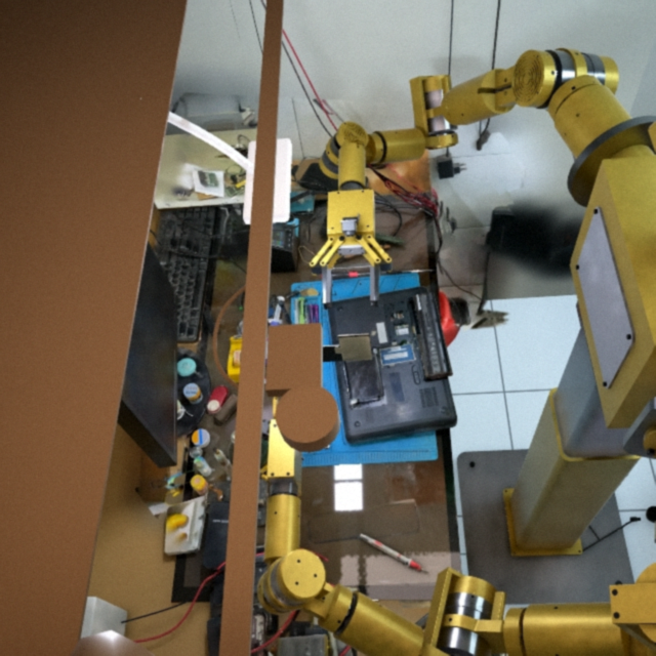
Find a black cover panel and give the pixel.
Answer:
[335, 354]

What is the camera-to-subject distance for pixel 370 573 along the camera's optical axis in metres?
1.29

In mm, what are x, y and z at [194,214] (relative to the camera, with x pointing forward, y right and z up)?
(1765, -341, 288)

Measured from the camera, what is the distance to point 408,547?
4.273ft

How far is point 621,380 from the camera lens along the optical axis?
3.135ft

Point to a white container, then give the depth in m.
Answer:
[177, 521], 1.362 m

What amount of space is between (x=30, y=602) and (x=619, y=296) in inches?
30.69

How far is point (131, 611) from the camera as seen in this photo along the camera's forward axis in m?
1.30

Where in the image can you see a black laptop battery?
(432,327)

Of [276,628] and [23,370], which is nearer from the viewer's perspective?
[23,370]

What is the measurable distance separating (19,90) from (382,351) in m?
0.88

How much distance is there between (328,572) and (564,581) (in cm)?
93.1

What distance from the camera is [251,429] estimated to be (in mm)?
614

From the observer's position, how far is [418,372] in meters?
1.45

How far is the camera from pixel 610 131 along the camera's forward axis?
1.03 metres

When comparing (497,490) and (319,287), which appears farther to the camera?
(497,490)

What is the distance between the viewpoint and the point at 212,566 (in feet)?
4.22

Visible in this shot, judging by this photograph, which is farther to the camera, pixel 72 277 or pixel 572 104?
pixel 572 104

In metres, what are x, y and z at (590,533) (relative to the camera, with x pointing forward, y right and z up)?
(1.973, 0.748, -0.585)

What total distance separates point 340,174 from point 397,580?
754 millimetres

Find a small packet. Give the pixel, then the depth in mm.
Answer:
(215, 185), 1527 mm
